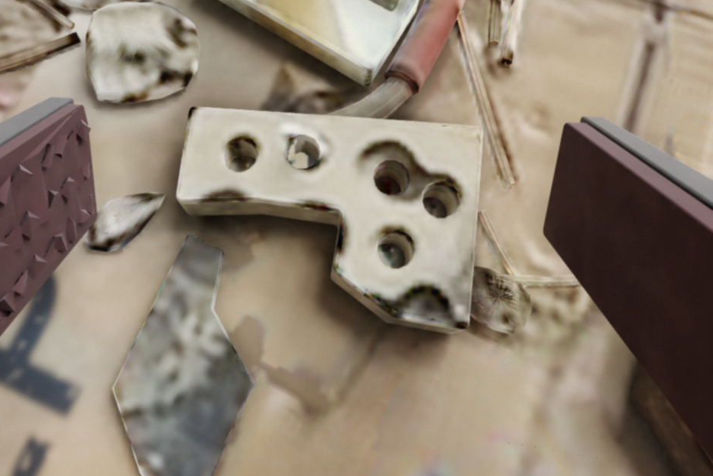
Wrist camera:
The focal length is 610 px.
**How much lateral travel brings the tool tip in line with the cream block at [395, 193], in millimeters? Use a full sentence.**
Taken left-right from the claw, the cream block at [395, 193] is located 14 millimeters to the right.

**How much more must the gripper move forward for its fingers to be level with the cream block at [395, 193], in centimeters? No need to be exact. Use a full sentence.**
The axial distance from the jaws to the cream block at [395, 193] is 2 centimeters.

